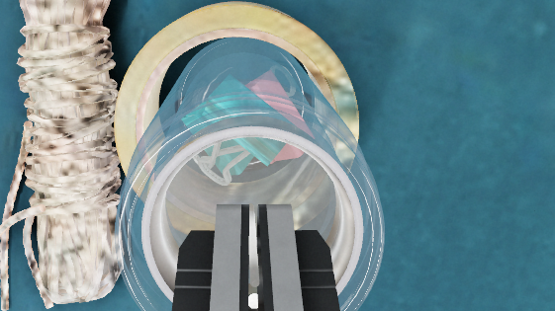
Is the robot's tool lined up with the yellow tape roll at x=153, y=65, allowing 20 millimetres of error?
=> no
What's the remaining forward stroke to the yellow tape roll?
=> 140 millimetres
